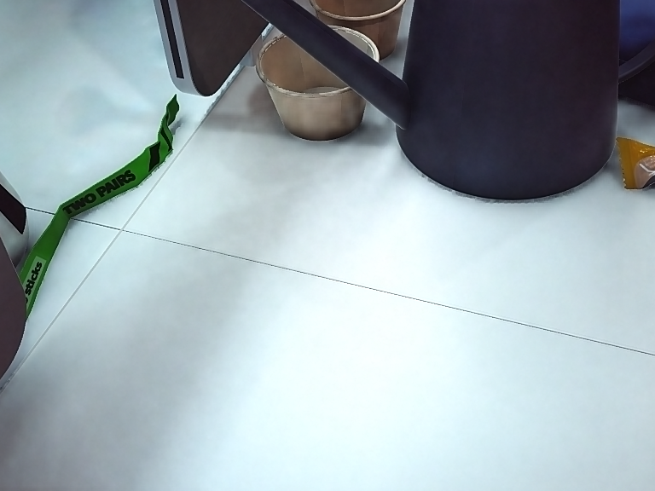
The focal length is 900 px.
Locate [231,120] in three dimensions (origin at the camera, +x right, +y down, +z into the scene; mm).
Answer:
(-70, -91, 661)

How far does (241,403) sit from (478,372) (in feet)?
0.43

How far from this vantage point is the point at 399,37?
28.45 inches

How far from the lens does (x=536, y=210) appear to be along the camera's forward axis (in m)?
0.57

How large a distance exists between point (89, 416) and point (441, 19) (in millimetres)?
301

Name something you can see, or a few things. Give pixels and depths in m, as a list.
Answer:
- long green strap [147,158]: 0.623 m
- dark watering can [551,115]: 0.540 m

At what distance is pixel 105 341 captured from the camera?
0.52 m

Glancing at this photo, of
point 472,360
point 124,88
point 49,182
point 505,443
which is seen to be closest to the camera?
point 505,443

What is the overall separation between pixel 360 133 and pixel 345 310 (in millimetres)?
165

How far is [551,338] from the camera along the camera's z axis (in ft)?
1.65

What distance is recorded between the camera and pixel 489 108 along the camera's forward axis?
21.28 inches

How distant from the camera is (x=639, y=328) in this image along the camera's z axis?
502 mm

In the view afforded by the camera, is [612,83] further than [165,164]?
No

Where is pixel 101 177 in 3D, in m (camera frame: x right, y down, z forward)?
(-0.156, -0.047, 0.626)

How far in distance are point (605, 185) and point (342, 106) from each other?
0.18 m

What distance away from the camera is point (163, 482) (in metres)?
0.46

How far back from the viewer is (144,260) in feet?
1.86

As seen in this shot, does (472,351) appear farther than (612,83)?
No
